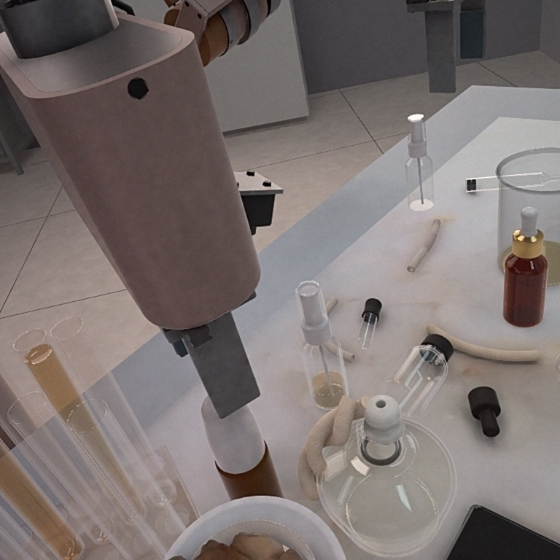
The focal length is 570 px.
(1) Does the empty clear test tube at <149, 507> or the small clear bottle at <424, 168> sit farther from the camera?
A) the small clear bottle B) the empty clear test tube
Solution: A) the small clear bottle
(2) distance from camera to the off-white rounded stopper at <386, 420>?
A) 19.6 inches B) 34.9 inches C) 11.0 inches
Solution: C) 11.0 inches
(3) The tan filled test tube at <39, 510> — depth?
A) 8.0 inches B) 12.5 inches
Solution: B) 12.5 inches
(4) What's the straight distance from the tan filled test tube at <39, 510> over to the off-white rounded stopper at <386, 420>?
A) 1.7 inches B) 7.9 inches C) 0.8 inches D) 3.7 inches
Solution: B) 7.9 inches
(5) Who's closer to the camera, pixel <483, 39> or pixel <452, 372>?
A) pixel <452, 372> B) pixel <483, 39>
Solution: A) pixel <452, 372>
